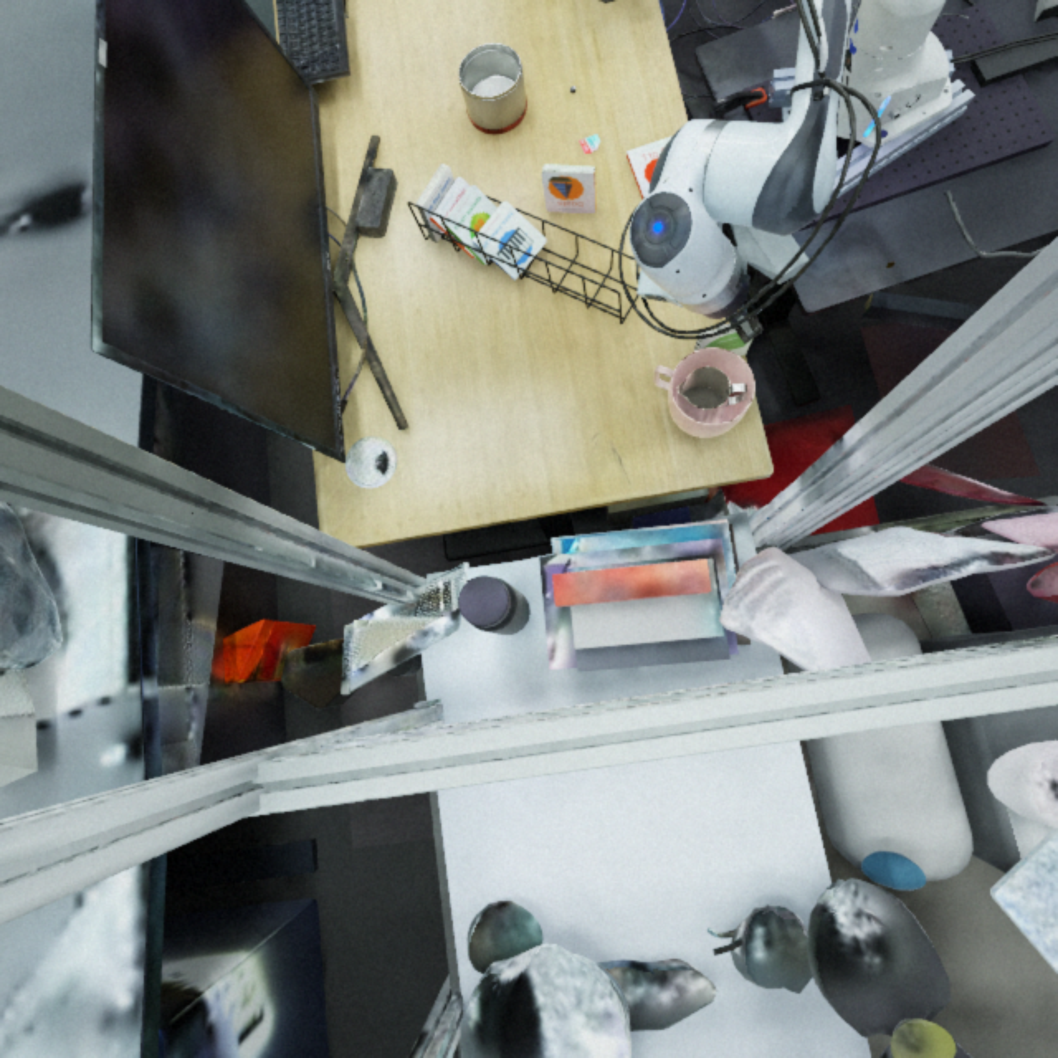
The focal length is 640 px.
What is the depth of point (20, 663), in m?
1.058
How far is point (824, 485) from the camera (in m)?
0.723
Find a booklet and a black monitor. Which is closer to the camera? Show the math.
Booklet: pixel (574, 185), depth: about 109.5 cm
Black monitor: pixel (248, 262), depth: about 90.5 cm
Comparison: 90.5 < 109.5
Answer: black monitor
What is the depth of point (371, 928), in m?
1.673
